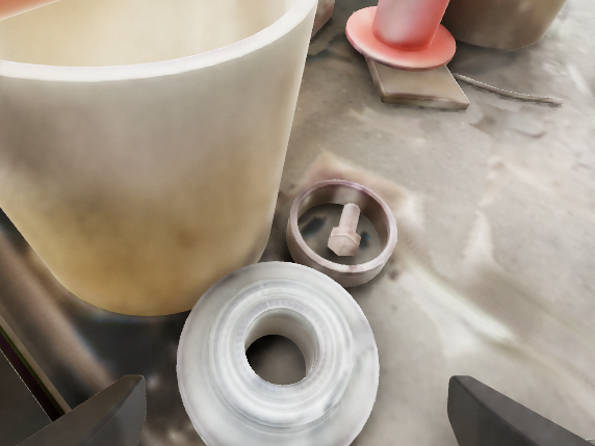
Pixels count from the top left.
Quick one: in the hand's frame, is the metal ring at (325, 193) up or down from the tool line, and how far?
1.5 inches up

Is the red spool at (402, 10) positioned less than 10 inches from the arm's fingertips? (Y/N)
Y

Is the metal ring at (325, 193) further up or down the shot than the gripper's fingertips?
up

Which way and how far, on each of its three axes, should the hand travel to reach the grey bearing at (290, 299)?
0.0 inches left, 0.7 inches up, 0.5 inches forward

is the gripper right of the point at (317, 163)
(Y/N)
N

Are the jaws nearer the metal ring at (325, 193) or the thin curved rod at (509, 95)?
the metal ring

